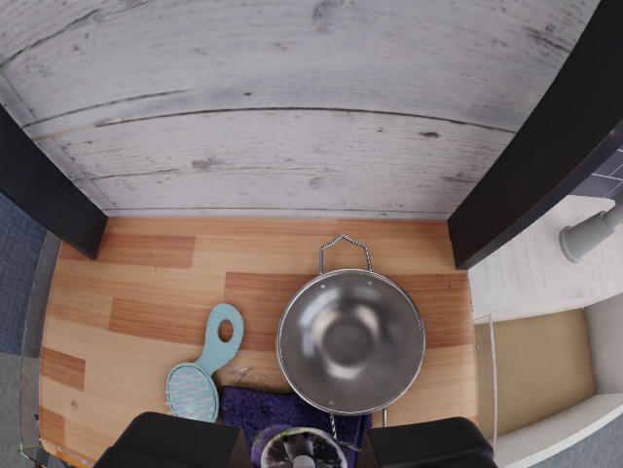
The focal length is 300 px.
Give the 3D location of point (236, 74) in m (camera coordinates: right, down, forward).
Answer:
(-0.035, -0.074, 0.121)

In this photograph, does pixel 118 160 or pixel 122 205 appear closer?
pixel 118 160

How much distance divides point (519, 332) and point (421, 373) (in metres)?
0.219

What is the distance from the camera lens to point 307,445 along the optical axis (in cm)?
13.1

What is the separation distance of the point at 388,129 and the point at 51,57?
18.8 centimetres

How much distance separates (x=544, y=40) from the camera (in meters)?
0.086

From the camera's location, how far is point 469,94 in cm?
12.5

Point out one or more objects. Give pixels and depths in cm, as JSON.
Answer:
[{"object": "silver metal container", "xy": [356, 314], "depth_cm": 21.4}, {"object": "light blue hairbrush", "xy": [199, 398], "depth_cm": 17.9}]

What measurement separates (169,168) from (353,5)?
0.506 feet

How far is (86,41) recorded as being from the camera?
8.9cm

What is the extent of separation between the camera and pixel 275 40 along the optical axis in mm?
105

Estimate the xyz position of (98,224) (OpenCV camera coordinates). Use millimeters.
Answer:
(-204, -9, 234)

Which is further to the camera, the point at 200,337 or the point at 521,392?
the point at 521,392

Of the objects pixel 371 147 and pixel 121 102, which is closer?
pixel 121 102

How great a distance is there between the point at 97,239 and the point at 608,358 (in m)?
0.662

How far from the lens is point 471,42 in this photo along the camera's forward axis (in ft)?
0.321

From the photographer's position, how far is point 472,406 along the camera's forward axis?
7.29 inches

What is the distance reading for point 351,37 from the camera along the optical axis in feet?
0.340
